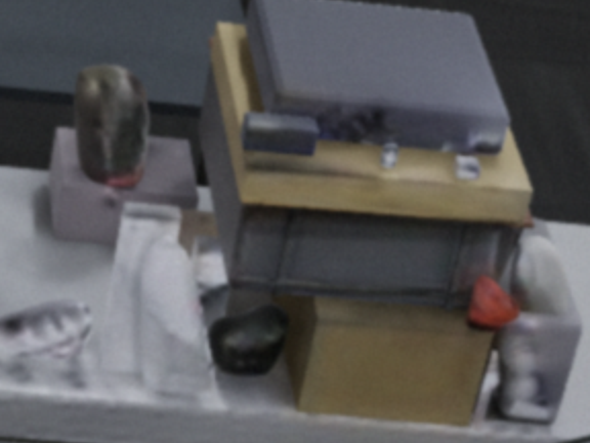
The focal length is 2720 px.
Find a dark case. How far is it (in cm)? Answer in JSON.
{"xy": [410, 95], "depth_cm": 272.9}
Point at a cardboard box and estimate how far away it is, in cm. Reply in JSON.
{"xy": [326, 361], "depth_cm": 280.4}
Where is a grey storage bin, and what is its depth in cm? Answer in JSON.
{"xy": [314, 263], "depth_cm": 276.8}
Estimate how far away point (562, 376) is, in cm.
285.3
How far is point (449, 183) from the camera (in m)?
2.707
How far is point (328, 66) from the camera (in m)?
2.749
